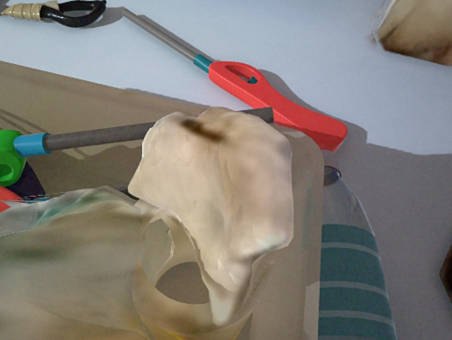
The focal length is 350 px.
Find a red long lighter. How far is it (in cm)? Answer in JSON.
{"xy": [329, 136], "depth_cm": 30.4}
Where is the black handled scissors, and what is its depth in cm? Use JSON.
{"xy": [50, 10], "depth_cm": 38.5}
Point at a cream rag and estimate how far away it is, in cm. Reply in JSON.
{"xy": [227, 224], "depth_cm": 12.5}
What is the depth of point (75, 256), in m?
0.12
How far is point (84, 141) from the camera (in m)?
0.19
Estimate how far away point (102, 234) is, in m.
0.13
